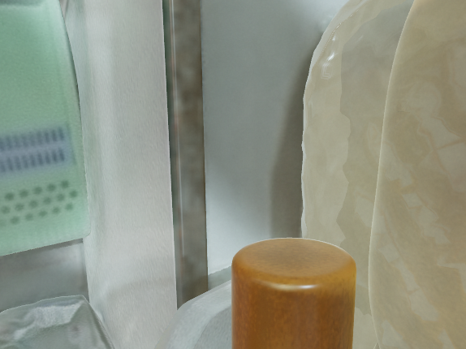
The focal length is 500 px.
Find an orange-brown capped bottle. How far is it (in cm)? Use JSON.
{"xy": [314, 345], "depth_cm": 12.0}
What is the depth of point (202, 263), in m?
0.335
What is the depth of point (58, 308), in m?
0.564
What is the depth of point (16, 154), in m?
0.438
